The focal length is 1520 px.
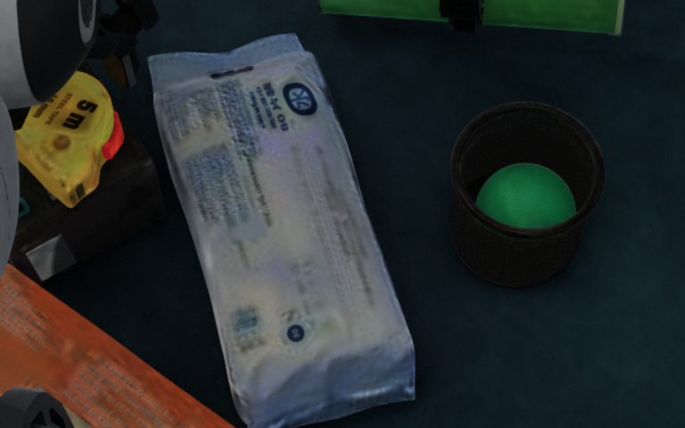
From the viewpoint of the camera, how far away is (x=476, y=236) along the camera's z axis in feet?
3.04

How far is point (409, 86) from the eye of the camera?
40.69 inches

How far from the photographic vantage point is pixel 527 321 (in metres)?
0.96

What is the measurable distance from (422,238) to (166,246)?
0.17 m

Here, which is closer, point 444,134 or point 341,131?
point 341,131

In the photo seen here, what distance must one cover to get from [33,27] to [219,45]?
443mm

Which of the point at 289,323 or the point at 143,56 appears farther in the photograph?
the point at 143,56

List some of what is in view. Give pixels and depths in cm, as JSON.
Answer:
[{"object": "black cup", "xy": [542, 261], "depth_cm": 93.7}]

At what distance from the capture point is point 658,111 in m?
1.02

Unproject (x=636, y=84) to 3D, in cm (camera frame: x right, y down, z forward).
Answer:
(20.0, -8.8, 103.4)

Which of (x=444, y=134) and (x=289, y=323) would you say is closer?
(x=289, y=323)

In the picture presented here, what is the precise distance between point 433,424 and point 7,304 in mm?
266

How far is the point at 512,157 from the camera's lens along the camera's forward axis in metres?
0.98

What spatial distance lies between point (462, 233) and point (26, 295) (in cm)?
26.8

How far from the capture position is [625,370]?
3.094 ft

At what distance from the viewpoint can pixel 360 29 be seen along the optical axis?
3.457 ft

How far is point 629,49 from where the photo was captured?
1.05 meters

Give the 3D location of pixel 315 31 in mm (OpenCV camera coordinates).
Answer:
(-19, -126, 1053)
